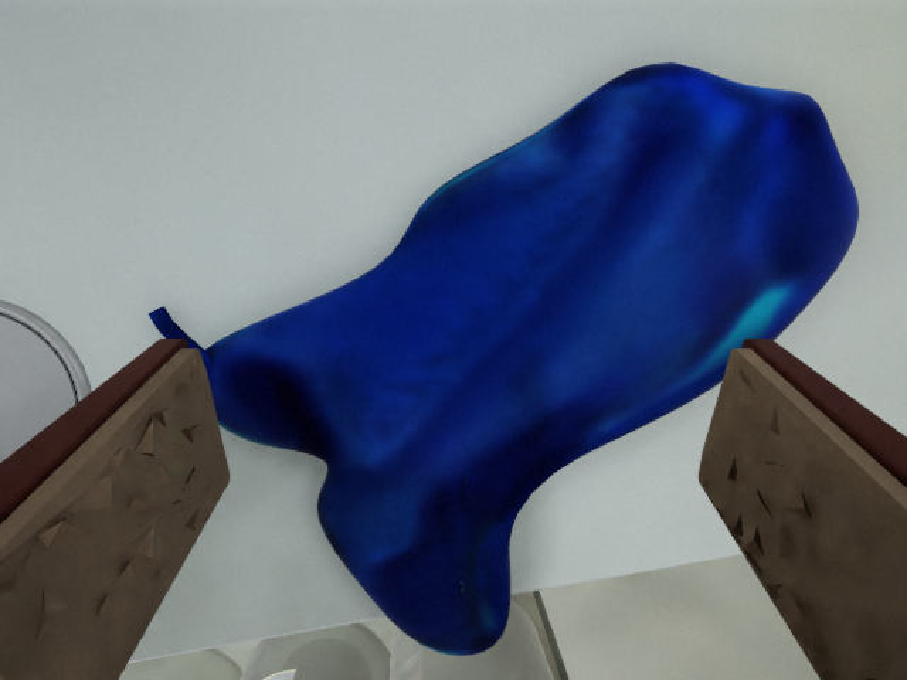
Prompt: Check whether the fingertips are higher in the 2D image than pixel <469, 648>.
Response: yes

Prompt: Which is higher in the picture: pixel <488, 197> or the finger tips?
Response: pixel <488, 197>

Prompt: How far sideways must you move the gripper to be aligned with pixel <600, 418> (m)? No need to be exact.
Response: right: 0.04

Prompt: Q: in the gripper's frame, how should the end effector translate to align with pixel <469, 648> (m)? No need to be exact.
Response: right: 0.00, down: 0.11

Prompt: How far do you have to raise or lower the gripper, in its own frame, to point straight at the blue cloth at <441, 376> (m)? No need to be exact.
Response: down: 0.03

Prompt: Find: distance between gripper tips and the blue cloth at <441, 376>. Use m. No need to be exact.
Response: 0.07

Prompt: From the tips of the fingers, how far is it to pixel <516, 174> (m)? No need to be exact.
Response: 0.10

